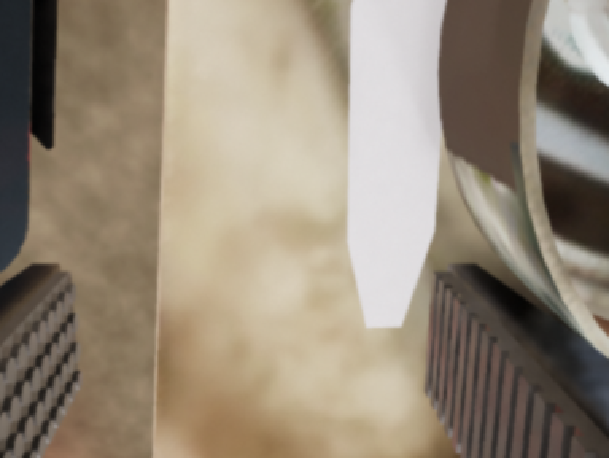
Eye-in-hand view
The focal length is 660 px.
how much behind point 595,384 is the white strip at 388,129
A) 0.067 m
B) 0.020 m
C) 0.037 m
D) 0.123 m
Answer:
A)
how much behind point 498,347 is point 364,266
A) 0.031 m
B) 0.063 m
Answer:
B)
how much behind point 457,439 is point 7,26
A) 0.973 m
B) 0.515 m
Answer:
B)
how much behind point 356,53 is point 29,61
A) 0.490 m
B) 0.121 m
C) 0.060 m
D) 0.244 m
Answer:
A)
